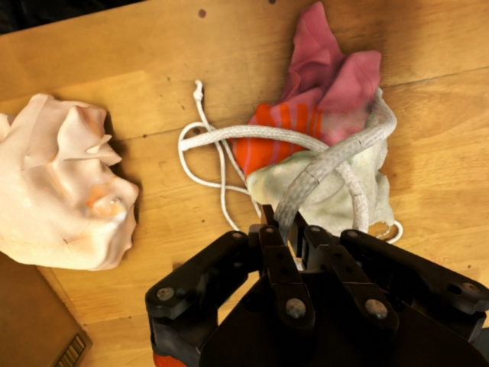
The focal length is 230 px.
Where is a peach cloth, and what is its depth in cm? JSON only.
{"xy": [53, 173], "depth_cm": 23.6}
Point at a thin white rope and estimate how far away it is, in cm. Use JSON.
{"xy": [196, 93], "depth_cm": 26.8}
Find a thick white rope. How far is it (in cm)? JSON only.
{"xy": [350, 147], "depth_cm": 13.5}
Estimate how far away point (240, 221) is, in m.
0.35
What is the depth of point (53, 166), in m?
0.23
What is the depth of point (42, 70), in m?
0.28
